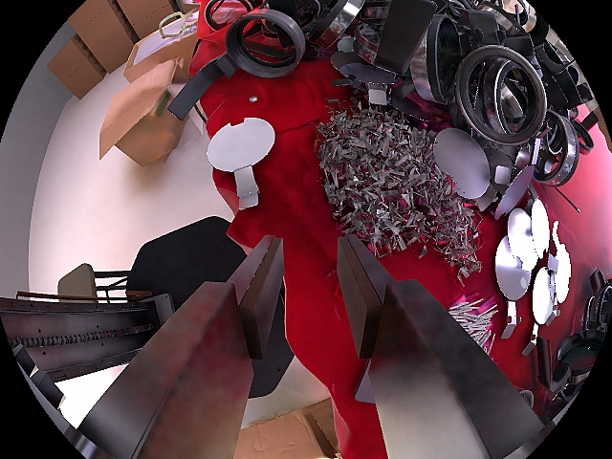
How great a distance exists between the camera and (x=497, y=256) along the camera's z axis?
127 mm

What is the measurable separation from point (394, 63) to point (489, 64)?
83 millimetres

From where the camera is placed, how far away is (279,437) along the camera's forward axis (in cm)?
43.8

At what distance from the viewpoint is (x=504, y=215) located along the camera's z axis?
135 millimetres

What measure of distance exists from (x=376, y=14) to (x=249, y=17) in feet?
0.378

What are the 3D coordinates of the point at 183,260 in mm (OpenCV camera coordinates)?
(-350, 89, 554)

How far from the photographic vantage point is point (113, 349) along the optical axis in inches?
11.84

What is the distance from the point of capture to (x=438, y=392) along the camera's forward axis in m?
0.016

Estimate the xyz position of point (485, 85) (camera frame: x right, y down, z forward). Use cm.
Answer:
(13.1, -10.5, 9.6)

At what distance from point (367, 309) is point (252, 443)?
777 mm

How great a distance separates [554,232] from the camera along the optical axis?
12.2 centimetres

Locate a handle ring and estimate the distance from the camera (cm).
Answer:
(246,57), 16.9 cm

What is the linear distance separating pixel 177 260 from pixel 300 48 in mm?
604

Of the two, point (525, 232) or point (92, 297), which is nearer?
point (525, 232)

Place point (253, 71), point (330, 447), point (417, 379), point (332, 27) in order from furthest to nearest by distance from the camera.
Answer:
1. point (330, 447)
2. point (253, 71)
3. point (332, 27)
4. point (417, 379)

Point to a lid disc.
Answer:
(226, 155)

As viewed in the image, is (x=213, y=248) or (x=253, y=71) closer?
(x=253, y=71)

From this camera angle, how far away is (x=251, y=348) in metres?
0.041

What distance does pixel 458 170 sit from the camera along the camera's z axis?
126 mm
